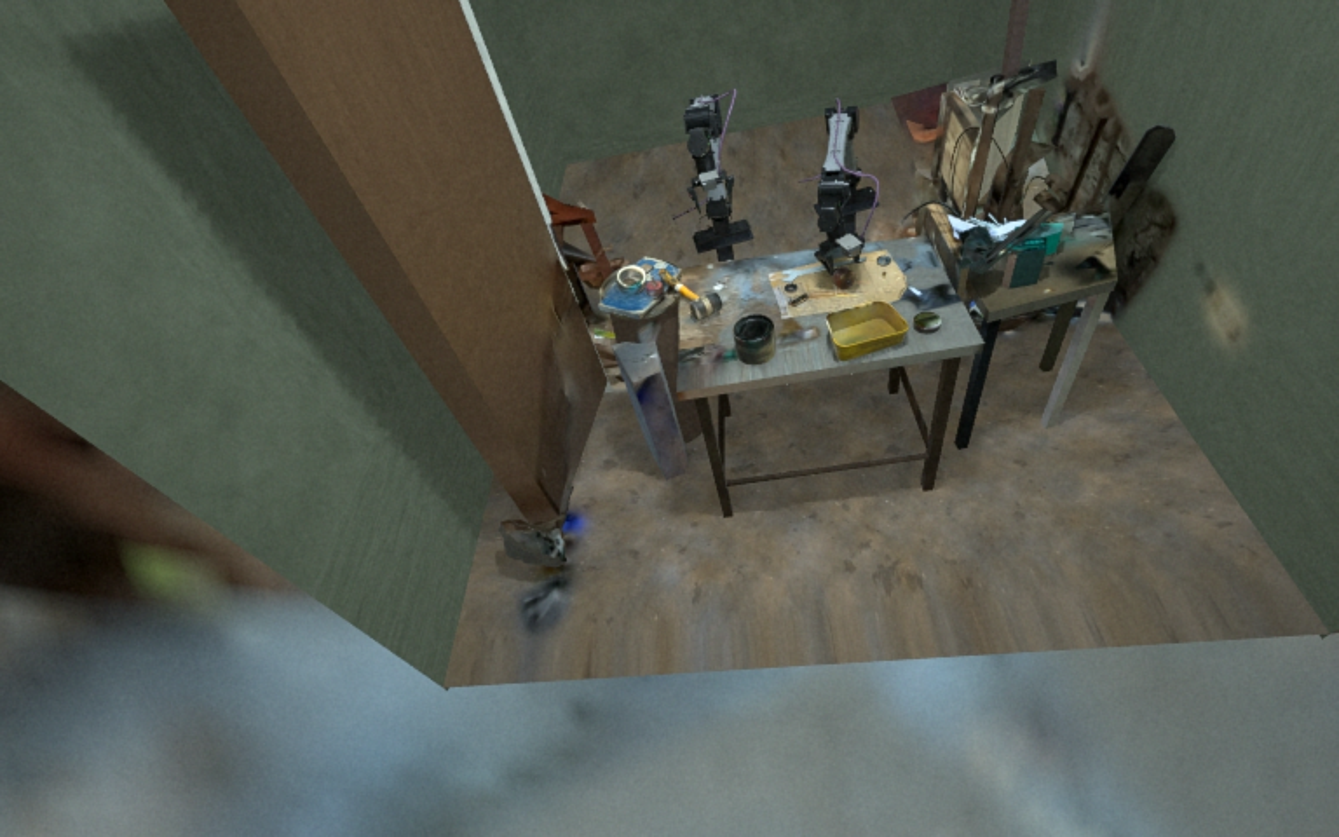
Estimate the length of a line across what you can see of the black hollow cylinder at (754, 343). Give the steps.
Real size ~ 15.2 cm
Edges: (754, 313), (754, 364)
Size in pixels = 364 - 313 = 51 px
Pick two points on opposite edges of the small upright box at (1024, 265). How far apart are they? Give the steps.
Real size ~ 14.3 cm
Edges: (1019, 287), (1031, 238)
Size in pixels = sqrt((1031 - 1019)**2 + (287 - 238)**2) = 50 px
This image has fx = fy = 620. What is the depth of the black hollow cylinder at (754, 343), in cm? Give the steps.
Depth = focal length * real size / size in pixels = 620 * 15.2 / 51 = 184.8 cm
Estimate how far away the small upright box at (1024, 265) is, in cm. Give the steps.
Depth = focal length * real size / size in pixels = 620 * 14.3 / 50 = 177.3 cm
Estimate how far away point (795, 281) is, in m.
2.051
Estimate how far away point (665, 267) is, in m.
2.247
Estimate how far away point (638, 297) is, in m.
2.171
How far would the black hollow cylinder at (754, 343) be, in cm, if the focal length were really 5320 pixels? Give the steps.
Depth = focal length * real size / size in pixels = 5320 * 15.2 / 51 = 1585.6 cm
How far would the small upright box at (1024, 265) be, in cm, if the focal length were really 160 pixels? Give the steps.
Depth = focal length * real size / size in pixels = 160 * 14.3 / 50 = 45.8 cm
